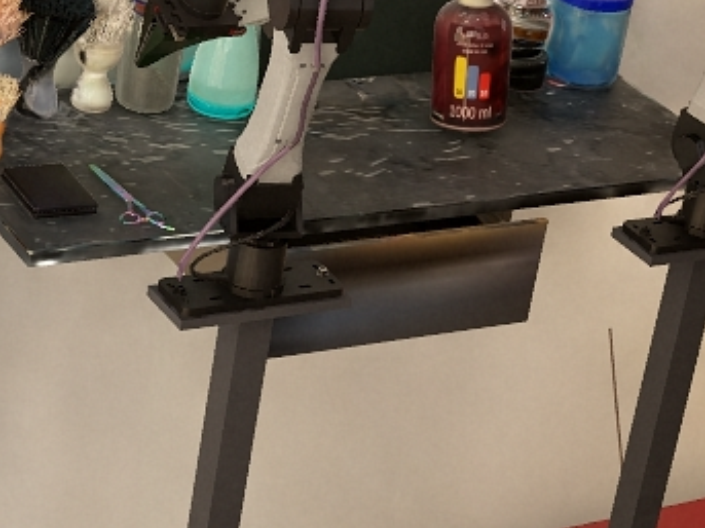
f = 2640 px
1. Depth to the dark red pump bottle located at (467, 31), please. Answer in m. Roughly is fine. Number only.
3.3
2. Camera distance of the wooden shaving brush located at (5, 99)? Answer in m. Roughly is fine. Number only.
3.0
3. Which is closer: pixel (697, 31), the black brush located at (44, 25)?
black brush located at (44, 25)
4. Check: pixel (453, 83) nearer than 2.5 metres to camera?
no
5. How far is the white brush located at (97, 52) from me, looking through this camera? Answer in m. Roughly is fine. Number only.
3.2
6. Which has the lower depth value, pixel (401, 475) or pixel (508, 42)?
pixel (508, 42)
